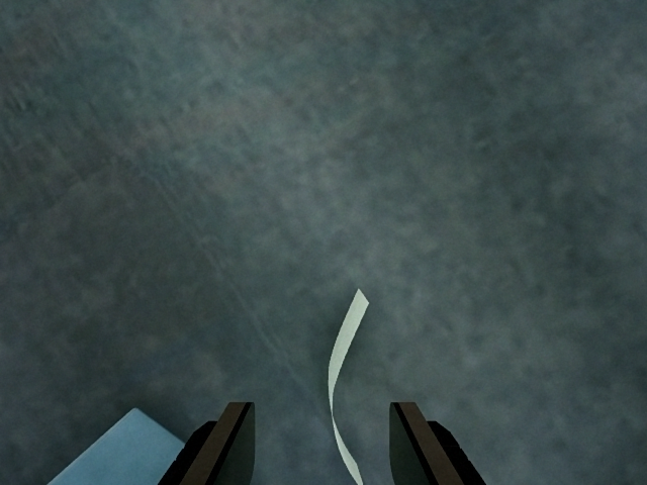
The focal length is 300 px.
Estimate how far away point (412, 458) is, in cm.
7.0
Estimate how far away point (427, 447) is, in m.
0.069
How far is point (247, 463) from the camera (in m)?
0.083
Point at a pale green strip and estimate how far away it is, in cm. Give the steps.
Position in the image: (343, 343)
Opposite edges: (328, 395), (361, 292)
Size in pixels = sqrt((361 - 328)^2 + (395 - 292)^2) = 108 px
Actual size ≈ 4.1 cm
Distance = focal length * actual size / size in pixels = 300 * 4.1 / 108 = 11.4 cm
